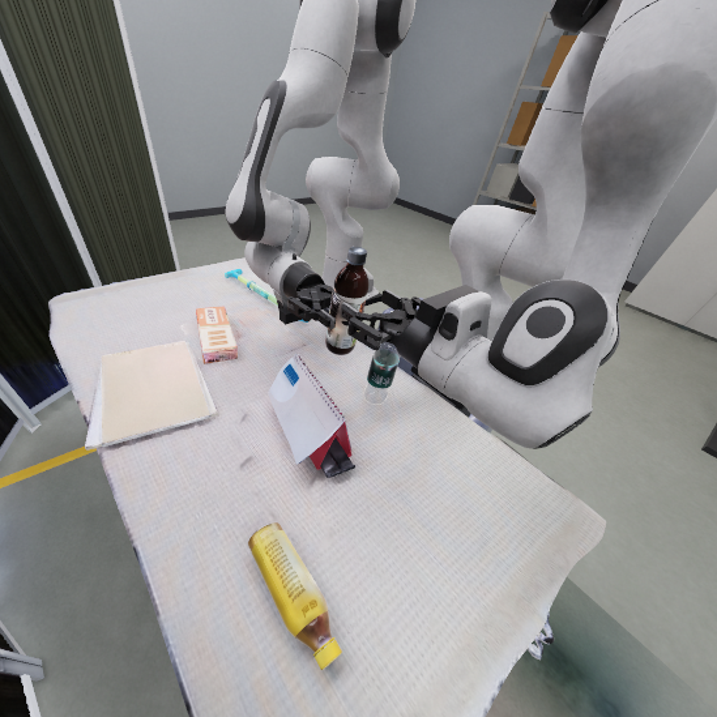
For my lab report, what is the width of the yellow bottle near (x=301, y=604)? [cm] Looks like 6.0 cm.
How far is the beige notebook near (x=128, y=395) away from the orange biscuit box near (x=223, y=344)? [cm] Roughly 25.6 cm in a straight line.
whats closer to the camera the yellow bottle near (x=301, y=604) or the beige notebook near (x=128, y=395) Going with the yellow bottle.
